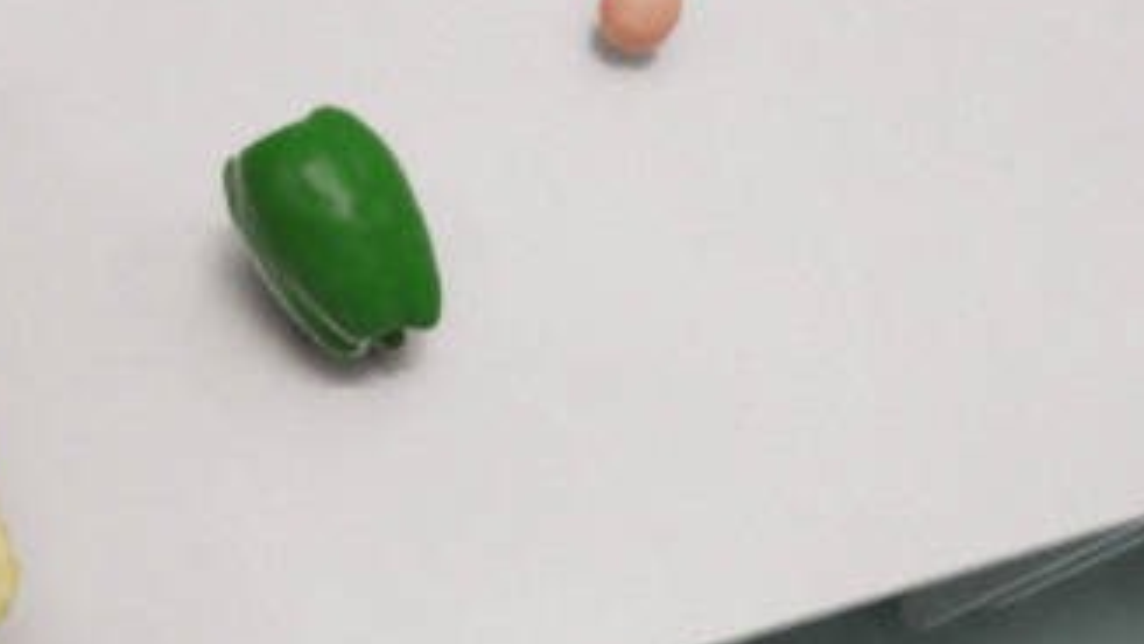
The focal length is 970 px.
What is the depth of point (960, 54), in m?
0.714
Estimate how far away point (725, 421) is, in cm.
50.2
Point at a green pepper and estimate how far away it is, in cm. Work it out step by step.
Pixel: (306, 183)
Edges: (279, 129), (403, 346)
Size in pixels = sqrt((403 - 279)^2 + (346 - 129)^2) = 250 px
Physical size: about 11.5 cm
Distance from the camera = focal length * physical size / size in pixels = 970 * 11.5 / 250 = 44.6 cm
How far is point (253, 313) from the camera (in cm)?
47.6
